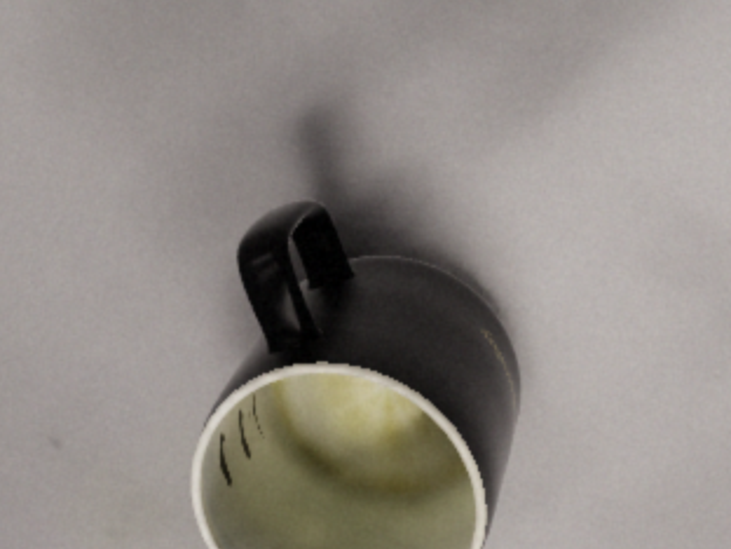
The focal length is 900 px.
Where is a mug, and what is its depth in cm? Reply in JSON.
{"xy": [296, 505], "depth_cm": 30.8}
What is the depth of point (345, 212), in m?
0.317
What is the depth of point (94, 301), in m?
0.344
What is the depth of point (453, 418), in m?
0.234
